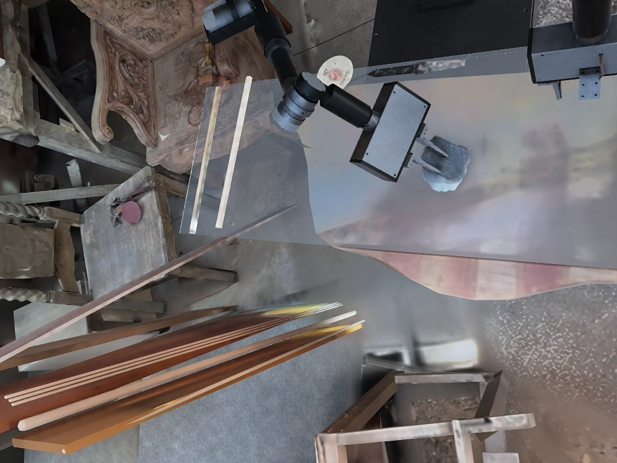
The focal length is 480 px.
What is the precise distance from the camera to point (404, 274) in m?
0.915

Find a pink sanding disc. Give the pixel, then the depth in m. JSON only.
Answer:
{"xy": [132, 216], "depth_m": 1.861}

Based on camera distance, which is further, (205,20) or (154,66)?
(154,66)

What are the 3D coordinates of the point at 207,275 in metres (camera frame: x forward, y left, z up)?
(2.004, 0.426, -0.187)

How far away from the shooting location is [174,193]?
6.663 ft

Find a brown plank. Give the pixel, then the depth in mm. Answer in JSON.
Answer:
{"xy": [152, 275], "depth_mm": 1325}

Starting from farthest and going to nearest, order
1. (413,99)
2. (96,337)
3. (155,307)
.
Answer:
(155,307) → (96,337) → (413,99)

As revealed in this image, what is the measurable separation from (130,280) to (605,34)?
1667 millimetres

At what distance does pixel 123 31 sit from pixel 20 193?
843 mm

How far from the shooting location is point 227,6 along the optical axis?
985 mm

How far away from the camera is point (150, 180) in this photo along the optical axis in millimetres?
1859

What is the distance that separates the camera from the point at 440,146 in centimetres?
91.9

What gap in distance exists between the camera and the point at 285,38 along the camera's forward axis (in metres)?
0.883

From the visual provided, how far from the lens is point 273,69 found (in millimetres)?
1746

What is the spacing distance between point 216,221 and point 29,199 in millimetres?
1377

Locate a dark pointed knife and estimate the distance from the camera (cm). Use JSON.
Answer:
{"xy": [426, 65], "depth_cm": 97.5}

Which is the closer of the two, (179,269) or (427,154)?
(427,154)

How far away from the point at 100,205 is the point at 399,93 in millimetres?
1587

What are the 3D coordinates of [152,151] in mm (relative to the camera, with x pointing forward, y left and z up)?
(1977, 650, 335)

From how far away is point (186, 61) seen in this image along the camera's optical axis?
1.986 metres
